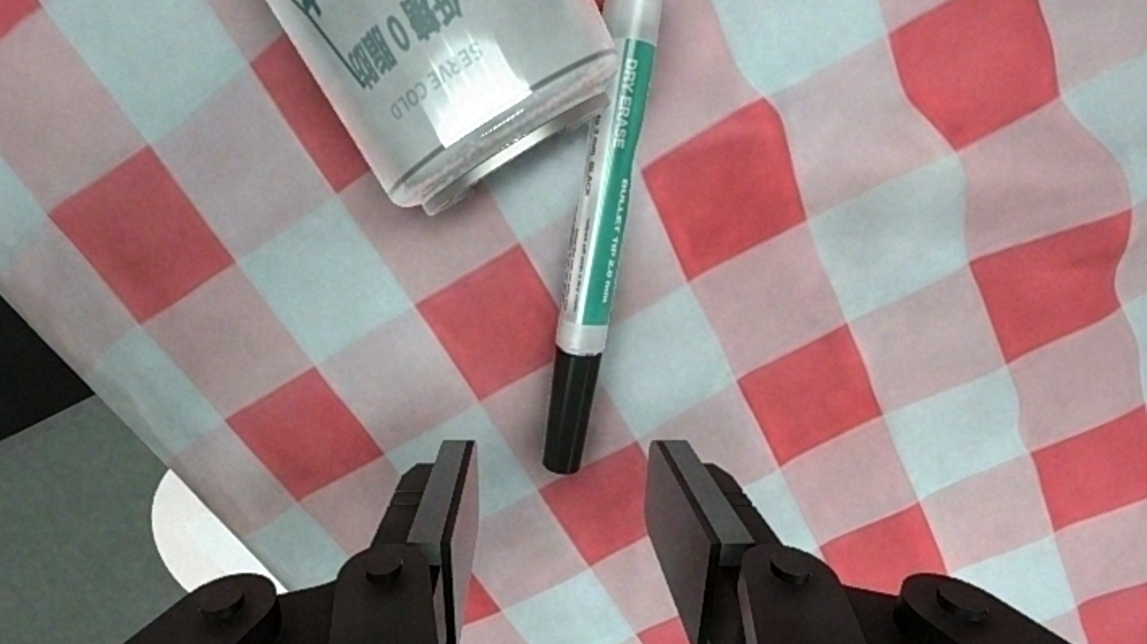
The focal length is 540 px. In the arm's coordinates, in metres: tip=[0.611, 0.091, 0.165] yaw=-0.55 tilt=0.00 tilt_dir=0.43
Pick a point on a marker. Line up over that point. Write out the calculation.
Marker: pixel (591, 245)
Spot straight below the gripper: (548, 370)
Gap right in the picture ≈ 0.011 m
Gap up in the picture ≈ 0.043 m
Picture right, in the arm's axes = (cos(yaw), sin(yaw)) = (cos(-0.55), sin(-0.55)) = (0.853, -0.523)
Picture up, in the arm's axes = (-sin(yaw), cos(yaw)) = (0.523, 0.853)
Move = gap right × picture right + gap up × picture up = 0.011 × (0.853, -0.523) + 0.043 × (0.523, 0.853) = (0.032, 0.031) m
Goal = tip + move = (0.611, 0.091) + (0.032, 0.031) = (0.643, 0.122) m
Distance to move = √(0.032² + 0.031²) = 0.045 m
Already lined up (within 0.02 m)? 0.045 ≥ 0.02, so no
